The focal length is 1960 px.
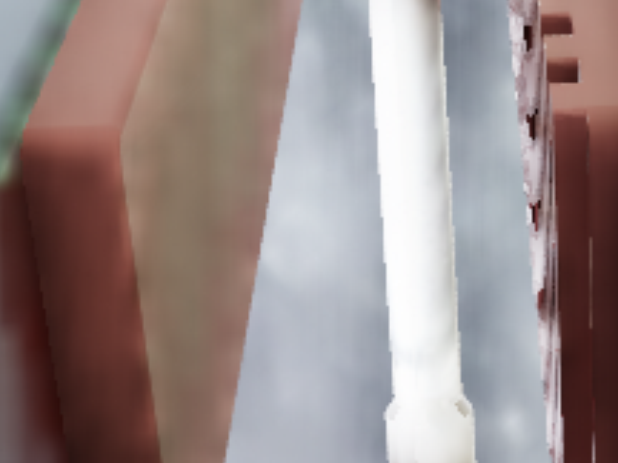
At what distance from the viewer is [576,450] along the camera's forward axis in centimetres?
6.6

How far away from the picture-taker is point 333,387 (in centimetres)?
14.3

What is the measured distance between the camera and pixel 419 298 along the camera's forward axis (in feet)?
0.428

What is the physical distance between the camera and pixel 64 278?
63 millimetres

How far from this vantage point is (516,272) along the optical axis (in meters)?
0.142

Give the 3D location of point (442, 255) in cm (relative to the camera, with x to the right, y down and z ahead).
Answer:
(0.9, 0.2, 13.0)

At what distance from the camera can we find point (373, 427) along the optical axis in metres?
0.143

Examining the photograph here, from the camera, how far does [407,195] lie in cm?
12.8

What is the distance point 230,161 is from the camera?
8.8 cm

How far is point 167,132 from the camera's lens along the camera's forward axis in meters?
0.071
